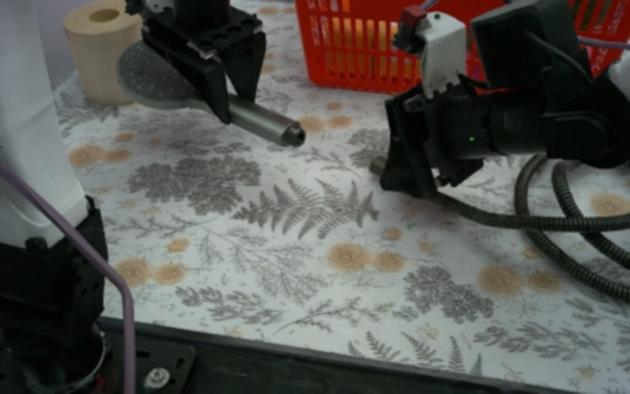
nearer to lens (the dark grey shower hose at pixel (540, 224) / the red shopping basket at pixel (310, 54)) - The dark grey shower hose.
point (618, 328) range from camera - 21 inches.
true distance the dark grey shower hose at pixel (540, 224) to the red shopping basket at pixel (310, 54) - 16 inches.
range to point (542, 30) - 18 inches.
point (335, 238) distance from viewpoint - 25 inches.
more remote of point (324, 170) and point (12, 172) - Point (324, 170).
